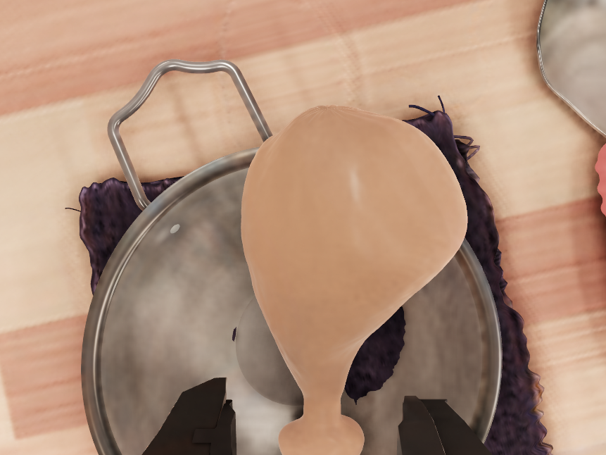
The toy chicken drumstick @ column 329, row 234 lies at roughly 153 mm from the camera.
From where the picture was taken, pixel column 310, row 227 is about 155 mm away.
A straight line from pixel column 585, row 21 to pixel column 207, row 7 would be 103 mm long.
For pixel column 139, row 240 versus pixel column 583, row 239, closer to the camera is pixel column 139, row 240.
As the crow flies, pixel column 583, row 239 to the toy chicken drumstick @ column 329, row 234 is 98 mm.
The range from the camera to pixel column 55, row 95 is 229 mm.
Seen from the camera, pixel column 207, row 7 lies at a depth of 227 mm.
